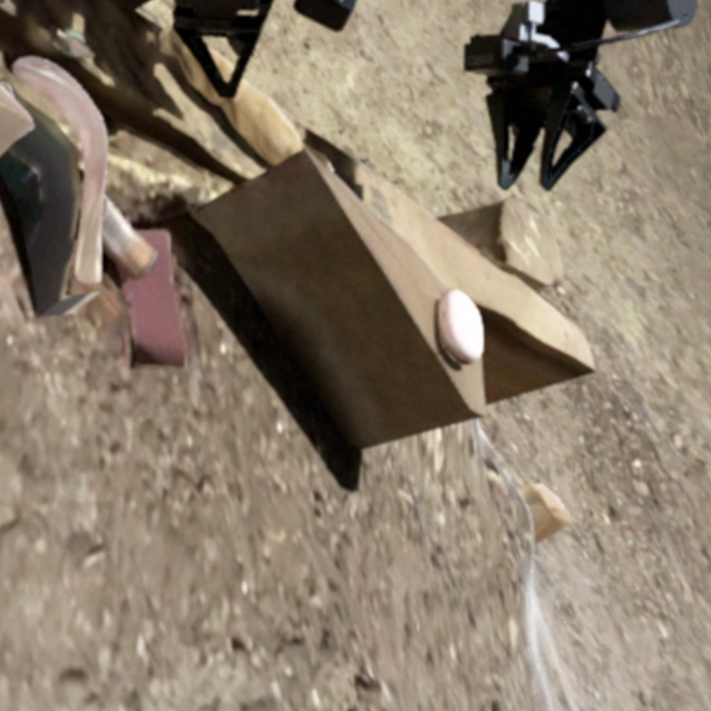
Depth estimate for the pale pink rounded block @ column 468, row 349, please. Roughly is fine. About 114 cm.
Depth check: is the brown wooden block @ column 390, row 383 in front of the surface at column 20, row 153 from the camera's point of view? nope
I'd like the distance from the camera to the surface at column 44, row 245. Roughly is fine. I'd estimate 92 cm.
